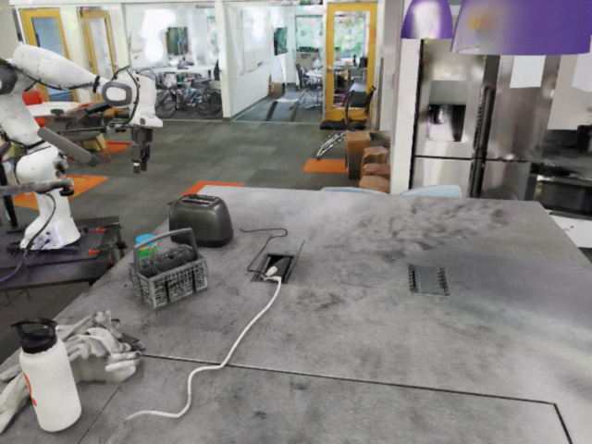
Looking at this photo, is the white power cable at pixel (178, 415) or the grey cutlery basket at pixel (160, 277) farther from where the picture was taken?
the grey cutlery basket

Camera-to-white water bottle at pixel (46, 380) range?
approximately 1.01 m

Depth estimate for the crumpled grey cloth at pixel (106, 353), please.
approximately 1.19 m

